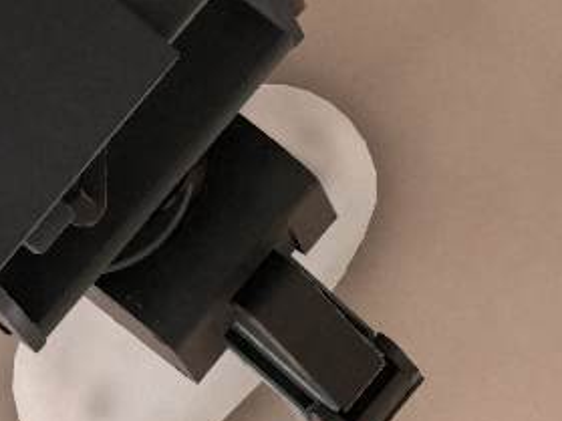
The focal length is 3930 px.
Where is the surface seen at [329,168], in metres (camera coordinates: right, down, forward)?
(0.013, -0.011, 1.039)

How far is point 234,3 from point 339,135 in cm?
15.5

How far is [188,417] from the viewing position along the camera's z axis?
1030 millimetres

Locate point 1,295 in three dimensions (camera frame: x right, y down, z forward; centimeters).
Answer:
(-6.1, 1.8, 85.0)

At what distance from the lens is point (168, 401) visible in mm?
1026

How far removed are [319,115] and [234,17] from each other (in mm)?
154

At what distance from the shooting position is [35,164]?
813 millimetres

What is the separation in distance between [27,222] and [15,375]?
0.772 ft

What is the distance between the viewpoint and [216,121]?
2.930ft

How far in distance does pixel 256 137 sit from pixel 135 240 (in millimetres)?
42

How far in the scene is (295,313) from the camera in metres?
0.928

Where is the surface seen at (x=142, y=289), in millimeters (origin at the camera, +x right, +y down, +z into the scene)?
(-32, 18, 913)

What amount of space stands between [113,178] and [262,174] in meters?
0.043

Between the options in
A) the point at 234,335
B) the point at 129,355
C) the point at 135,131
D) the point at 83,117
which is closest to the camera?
the point at 83,117

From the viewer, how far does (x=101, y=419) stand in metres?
1.027

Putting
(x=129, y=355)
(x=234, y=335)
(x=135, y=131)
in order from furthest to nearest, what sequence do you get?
(x=129, y=355)
(x=234, y=335)
(x=135, y=131)

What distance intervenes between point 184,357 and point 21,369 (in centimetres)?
12.6

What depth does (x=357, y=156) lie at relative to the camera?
41.27 inches

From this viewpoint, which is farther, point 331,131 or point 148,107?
point 331,131

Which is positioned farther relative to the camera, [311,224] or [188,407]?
[188,407]

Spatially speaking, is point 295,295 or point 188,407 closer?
point 295,295

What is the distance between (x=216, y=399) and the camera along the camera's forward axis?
1.032 m

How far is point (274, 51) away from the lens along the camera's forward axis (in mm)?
895
